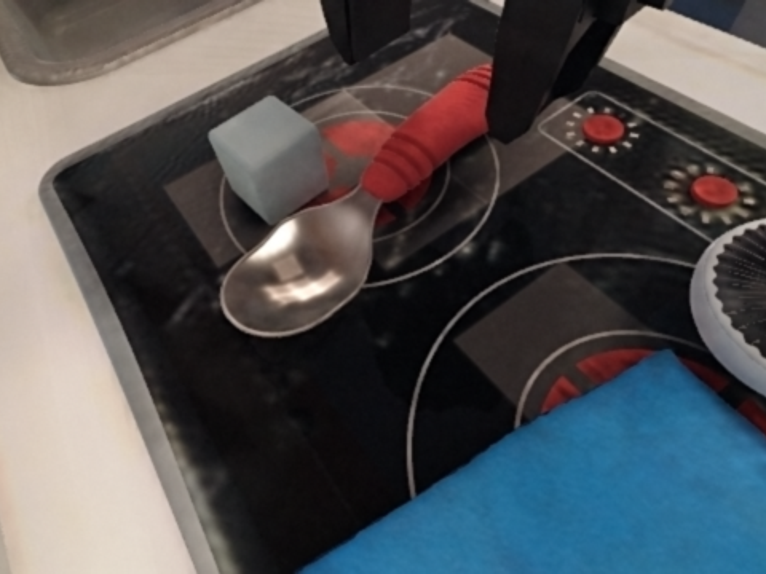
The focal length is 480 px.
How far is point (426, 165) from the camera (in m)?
0.135
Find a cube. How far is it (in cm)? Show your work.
Pixel: (283, 180)
Edges: (245, 110), (302, 205)
Size in the image = sqrt((302 - 245)^2 + (205 - 110)^2) = 111 px
Physical size ≈ 3.2 cm
Depth = focal length * physical size / size in the image = 480 * 3.2 / 111 = 13.8 cm
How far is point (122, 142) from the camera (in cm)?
18.1
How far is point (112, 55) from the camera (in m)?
0.217
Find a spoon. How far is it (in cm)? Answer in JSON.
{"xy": [270, 283], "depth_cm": 13.2}
